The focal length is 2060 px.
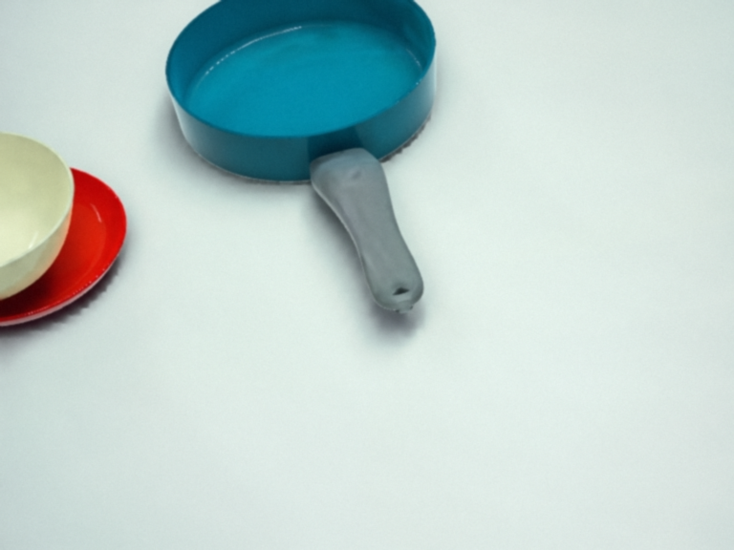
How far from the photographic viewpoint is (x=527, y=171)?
828mm

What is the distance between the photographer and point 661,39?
884 mm

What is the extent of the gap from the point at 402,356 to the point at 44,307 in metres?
0.139

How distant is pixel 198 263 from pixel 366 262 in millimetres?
79

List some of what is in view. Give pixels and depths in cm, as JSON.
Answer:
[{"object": "blue frying pan", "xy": [241, 86], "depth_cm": 88.7}]

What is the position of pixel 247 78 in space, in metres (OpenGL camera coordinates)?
(-0.052, 0.085, -0.891)

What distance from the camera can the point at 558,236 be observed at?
2.613 ft

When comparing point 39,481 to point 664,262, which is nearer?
point 39,481

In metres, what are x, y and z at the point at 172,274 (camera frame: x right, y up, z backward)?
(-0.076, 0.000, -0.805)

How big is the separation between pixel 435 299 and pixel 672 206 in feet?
0.337

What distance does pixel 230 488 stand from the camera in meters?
0.716

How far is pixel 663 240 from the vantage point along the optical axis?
0.788m

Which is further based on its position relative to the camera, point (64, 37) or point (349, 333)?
point (64, 37)

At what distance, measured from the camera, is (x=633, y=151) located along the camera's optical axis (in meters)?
0.830

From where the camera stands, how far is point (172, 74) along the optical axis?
86.6cm

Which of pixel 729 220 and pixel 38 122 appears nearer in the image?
pixel 729 220

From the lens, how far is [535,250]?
0.792 m

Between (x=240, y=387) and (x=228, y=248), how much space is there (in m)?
0.079
